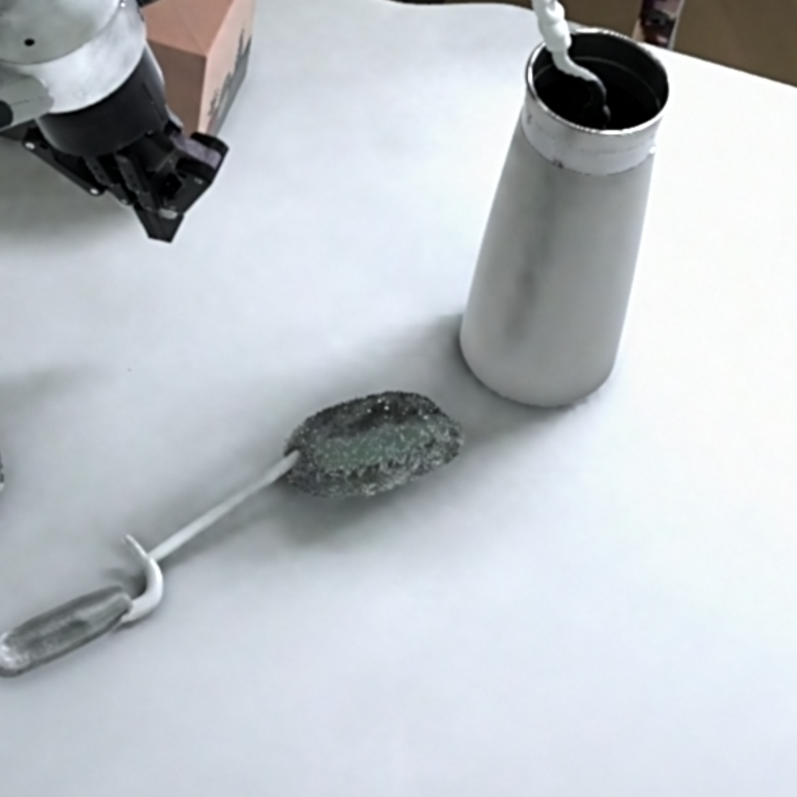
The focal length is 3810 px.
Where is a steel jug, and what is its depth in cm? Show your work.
Pixel: (543, 345)
Edge pixels: (492, 199), (642, 234)
Apparent size = sqrt((642 - 492)**2 + (234 - 199)**2) = 154 px
True size ~ 8.9 cm
Distance from the camera = focal length * true size / apparent size = 3810 * 8.9 / 154 = 220.2 cm
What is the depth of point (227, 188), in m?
2.380
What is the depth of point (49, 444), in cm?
222.4
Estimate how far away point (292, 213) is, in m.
2.370
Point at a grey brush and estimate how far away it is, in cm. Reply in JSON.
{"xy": [409, 428], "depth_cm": 219.0}
